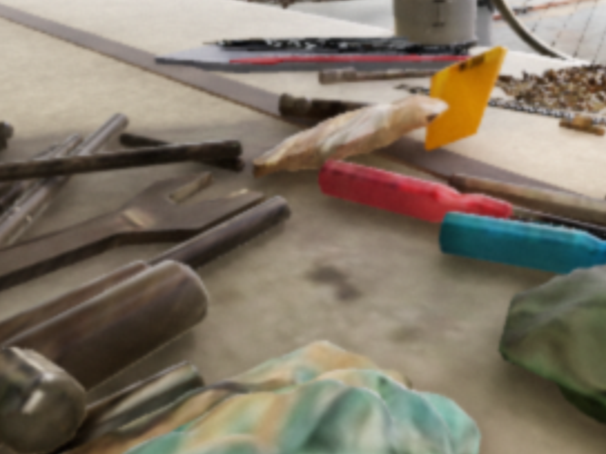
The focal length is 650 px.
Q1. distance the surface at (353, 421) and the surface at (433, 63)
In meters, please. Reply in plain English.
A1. Around 0.62 m.

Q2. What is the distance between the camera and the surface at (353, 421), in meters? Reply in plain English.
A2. About 0.19 m.

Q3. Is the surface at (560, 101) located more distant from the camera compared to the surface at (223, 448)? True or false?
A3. True

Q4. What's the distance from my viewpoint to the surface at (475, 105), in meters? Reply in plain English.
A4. I'd say 0.48 m.

